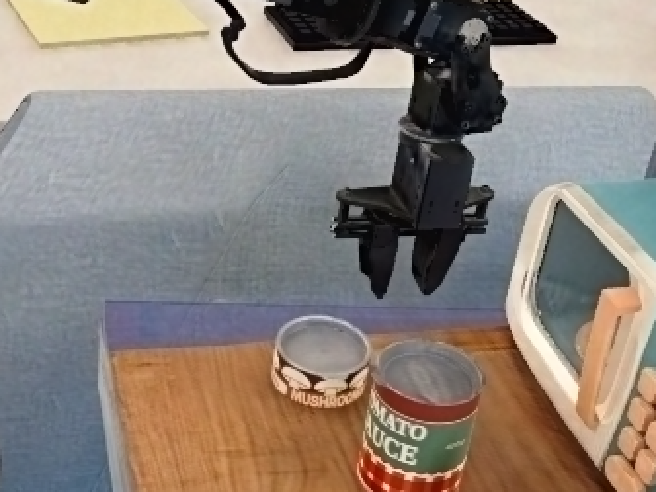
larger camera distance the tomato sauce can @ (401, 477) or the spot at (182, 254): the spot at (182, 254)
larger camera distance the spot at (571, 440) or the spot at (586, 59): the spot at (586, 59)
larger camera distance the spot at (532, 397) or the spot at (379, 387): the spot at (532, 397)
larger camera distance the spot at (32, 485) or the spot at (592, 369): the spot at (32, 485)
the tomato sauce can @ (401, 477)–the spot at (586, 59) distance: 88.1 centimetres
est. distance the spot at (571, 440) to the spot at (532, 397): 4.7 centimetres
